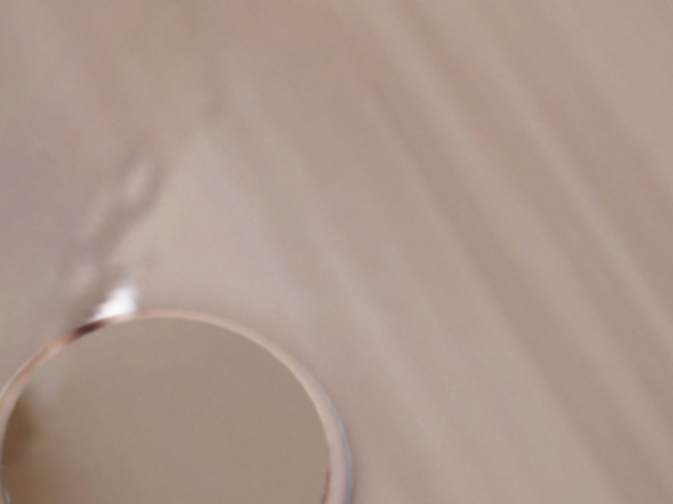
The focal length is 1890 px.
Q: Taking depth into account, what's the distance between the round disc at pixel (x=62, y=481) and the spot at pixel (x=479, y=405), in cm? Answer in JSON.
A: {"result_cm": 5.8}
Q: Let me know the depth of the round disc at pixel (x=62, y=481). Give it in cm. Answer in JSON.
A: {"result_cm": 23.6}
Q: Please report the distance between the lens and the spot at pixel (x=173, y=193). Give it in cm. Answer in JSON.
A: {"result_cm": 27.0}
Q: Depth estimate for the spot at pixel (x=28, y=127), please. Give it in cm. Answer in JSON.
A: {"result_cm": 27.4}
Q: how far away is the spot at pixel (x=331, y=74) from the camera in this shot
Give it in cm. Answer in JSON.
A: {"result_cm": 28.6}
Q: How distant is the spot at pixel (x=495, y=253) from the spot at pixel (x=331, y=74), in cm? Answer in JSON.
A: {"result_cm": 3.9}
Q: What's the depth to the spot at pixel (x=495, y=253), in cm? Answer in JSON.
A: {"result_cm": 27.0}
